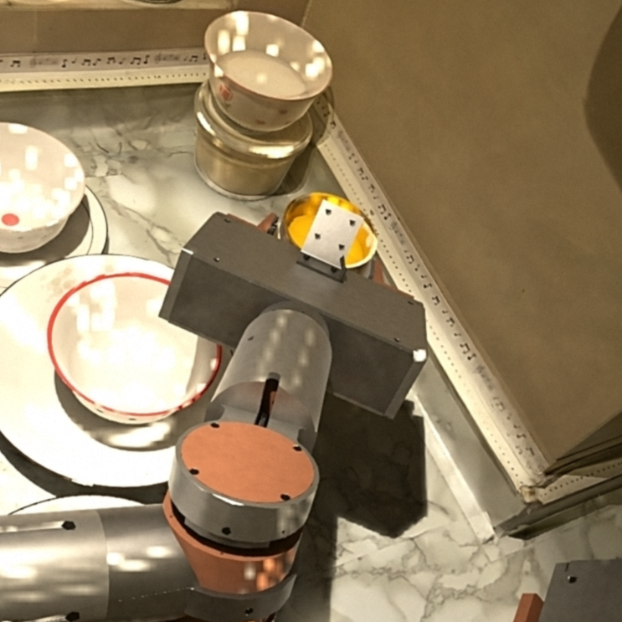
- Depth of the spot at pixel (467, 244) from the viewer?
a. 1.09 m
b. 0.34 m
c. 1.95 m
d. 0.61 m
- d
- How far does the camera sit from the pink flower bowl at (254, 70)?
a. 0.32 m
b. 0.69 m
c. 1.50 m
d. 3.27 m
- b
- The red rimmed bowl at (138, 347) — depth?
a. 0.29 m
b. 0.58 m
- b
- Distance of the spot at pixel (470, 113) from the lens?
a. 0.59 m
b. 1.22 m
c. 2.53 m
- a
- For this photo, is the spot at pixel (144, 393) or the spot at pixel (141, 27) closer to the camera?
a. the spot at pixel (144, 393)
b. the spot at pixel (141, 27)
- a
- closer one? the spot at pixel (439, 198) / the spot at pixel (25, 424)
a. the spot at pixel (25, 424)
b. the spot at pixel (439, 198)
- a
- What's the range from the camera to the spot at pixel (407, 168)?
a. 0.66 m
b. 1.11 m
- a
